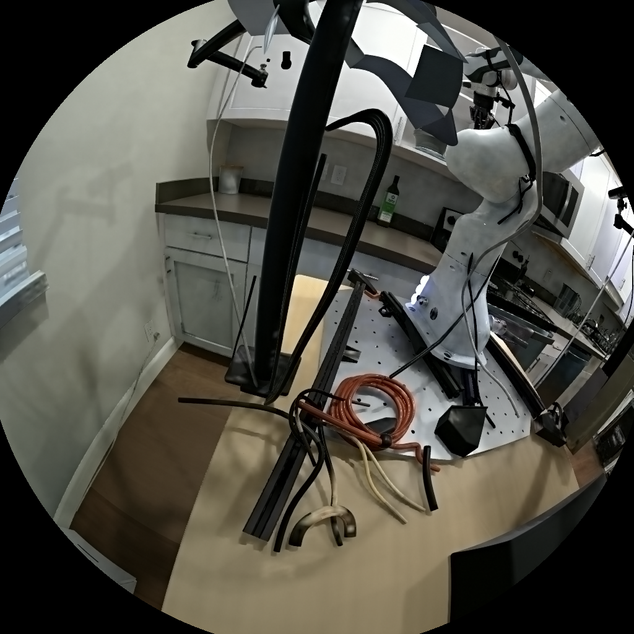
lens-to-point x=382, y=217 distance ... 120.6 centimeters
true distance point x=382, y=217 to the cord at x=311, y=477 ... 131.9 centimeters
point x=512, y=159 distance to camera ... 19.6 centimeters
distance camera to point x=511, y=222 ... 28.3 centimeters
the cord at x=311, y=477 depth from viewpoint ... 17.2 centimeters
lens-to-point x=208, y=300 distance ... 105.3 centimeters
